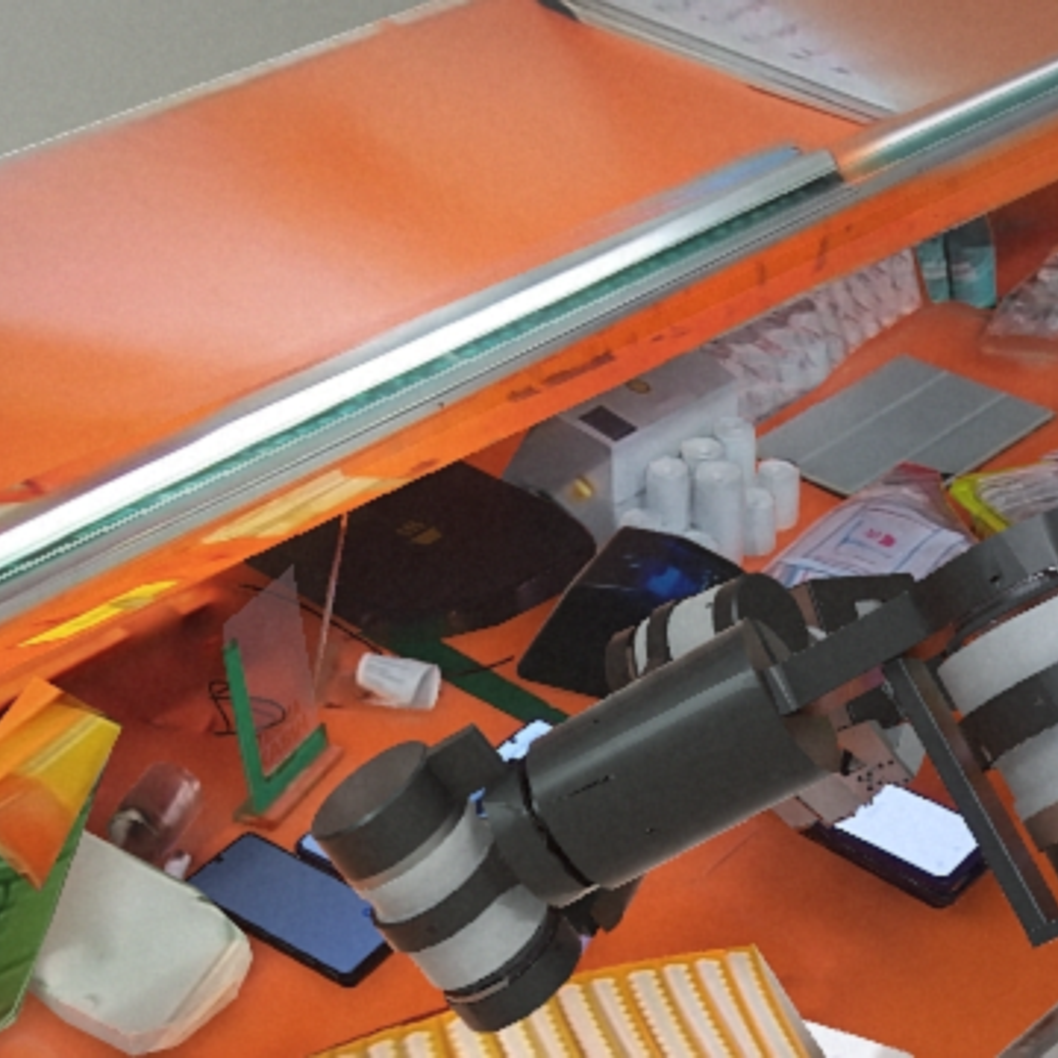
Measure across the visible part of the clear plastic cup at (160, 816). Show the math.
Physical size ≈ 5.3 cm
Opposite edges: (128, 790), (183, 834)
Apparent size = √((183 − 128)² + (834 − 790)²) = 70 px
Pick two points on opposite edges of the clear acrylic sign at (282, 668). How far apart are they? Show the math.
Physical size ≈ 19.0 cm
Opposite edges: (278, 579), (290, 815)
Apparent size = √((290 − 278)² + (815 − 579)²) = 236 px
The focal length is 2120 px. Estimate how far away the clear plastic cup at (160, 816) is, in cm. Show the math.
Distance from the camera = focal length × physical size / apparent size = 2120 × 5.3 / 70 = 160.5 cm
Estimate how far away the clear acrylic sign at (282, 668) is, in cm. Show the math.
Distance from the camera = focal length × physical size / apparent size = 2120 × 19.0 / 236 = 170.7 cm
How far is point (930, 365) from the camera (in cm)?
216.4
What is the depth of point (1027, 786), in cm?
89.9
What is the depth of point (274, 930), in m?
1.534
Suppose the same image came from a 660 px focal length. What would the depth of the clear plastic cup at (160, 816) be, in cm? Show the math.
Distance from the camera = focal length × physical size / apparent size = 660 × 5.3 / 70 = 50.0 cm
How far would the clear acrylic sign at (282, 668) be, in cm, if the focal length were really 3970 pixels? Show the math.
Distance from the camera = focal length × physical size / apparent size = 3970 × 19.0 / 236 = 319.6 cm
